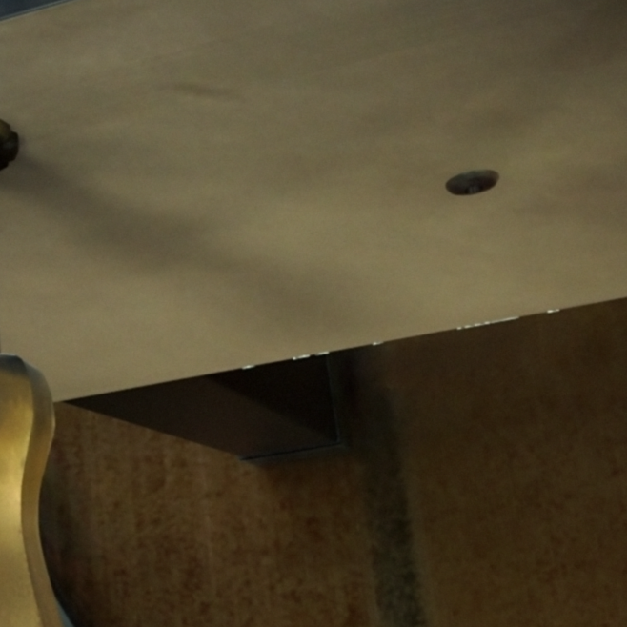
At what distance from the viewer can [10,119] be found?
0.670 feet

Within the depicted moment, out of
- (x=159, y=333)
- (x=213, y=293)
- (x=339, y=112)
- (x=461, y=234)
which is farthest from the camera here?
(x=159, y=333)

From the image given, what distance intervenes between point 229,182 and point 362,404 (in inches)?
30.45

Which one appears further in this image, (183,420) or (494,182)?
(183,420)

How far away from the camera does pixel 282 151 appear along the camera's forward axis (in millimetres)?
237

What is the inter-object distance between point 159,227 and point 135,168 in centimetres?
4.0

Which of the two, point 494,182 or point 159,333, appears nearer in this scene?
point 494,182

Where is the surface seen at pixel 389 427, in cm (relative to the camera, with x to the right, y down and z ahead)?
(7.5, 11.3, 99.9)

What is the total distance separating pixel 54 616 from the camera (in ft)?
0.611

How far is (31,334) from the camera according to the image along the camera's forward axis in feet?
1.179

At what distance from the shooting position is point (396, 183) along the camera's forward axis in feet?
0.874

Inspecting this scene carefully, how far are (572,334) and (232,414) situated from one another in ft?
1.292

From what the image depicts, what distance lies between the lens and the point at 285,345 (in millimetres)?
427

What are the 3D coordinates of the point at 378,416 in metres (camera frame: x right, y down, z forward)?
(0.065, 0.103, 1.004)

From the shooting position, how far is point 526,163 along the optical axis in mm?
265

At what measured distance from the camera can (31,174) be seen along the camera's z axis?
231mm

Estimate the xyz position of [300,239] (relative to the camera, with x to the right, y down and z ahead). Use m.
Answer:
(-0.004, -0.022, 0.299)

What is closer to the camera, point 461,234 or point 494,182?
point 494,182

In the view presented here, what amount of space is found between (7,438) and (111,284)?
0.137 metres

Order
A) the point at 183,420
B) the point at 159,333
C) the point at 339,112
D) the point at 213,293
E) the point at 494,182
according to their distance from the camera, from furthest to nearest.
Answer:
the point at 183,420 > the point at 159,333 > the point at 213,293 > the point at 494,182 > the point at 339,112

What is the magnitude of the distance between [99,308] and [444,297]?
131 millimetres

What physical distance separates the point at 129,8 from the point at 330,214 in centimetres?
11.8

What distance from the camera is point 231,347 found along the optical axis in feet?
1.369
